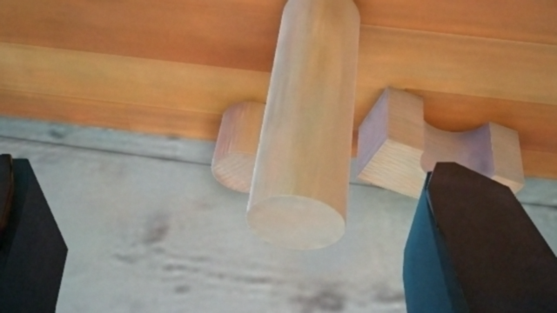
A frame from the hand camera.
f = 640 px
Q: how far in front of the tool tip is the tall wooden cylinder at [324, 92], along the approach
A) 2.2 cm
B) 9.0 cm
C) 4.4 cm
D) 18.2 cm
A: B
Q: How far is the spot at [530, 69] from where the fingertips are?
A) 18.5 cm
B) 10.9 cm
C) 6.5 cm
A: A
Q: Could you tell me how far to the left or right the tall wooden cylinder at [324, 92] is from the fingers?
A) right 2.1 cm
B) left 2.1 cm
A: A
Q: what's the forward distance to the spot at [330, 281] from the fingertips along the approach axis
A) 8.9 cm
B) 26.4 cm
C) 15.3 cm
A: A
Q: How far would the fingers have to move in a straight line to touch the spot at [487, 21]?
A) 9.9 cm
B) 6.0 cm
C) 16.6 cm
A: C
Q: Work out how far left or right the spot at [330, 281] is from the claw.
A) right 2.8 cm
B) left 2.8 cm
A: A
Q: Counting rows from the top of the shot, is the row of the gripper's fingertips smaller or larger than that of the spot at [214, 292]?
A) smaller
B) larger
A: A
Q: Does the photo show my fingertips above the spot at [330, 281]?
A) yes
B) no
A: A
